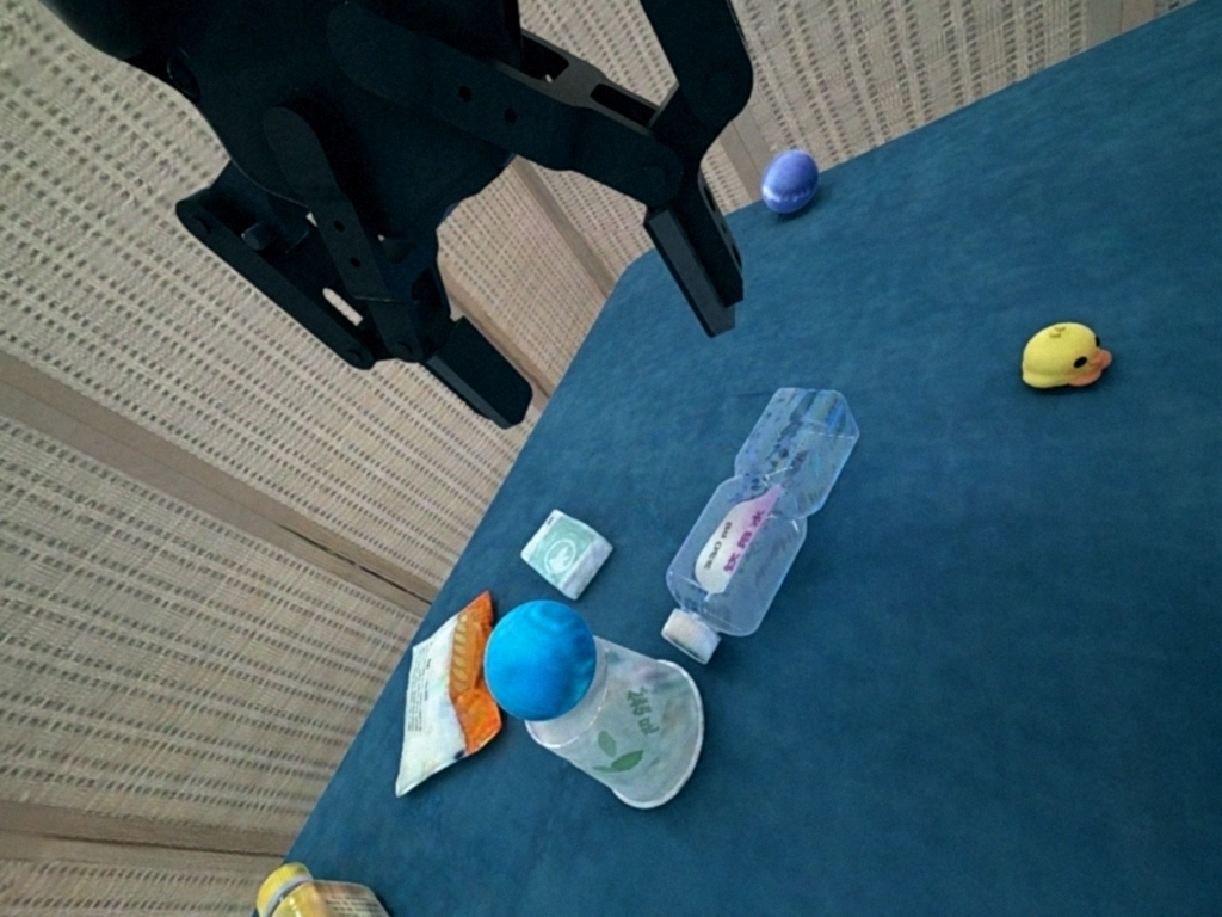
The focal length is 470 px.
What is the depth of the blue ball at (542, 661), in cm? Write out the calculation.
Actual span ~ 4.9 cm
Edge pixels: (484, 661), (596, 661)
Span in pixels = 596 - 484 = 112 px
Distance from the camera = focal length * actual span / span in pixels = 470 * 4.9 / 112 = 20.6 cm
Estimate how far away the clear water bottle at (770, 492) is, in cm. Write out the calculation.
Actual span ~ 16.0 cm
Edge pixels: (700, 622), (827, 389)
Span in pixels = sqrt((827 - 700)**2 + (622 - 389)**2) = 265 px
Distance from the camera = focal length * actual span / span in pixels = 470 * 16.0 / 265 = 28.4 cm
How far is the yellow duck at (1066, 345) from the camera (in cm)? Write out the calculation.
Actual span ~ 3.1 cm
Edge pixels: (1066, 323), (1066, 383)
Span in pixels = 383 - 323 = 60 px
Distance from the camera = focal length * actual span / span in pixels = 470 * 3.1 / 60 = 24.3 cm
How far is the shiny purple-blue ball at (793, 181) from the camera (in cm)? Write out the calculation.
Actual span ~ 6.1 cm
Edge pixels: (761, 181), (818, 181)
Span in pixels = 818 - 761 = 57 px
Distance from the camera = focal length * actual span / span in pixels = 470 * 6.1 / 57 = 50.3 cm
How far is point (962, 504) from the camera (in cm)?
24.8
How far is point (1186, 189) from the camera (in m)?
0.283
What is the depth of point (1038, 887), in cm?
16.0
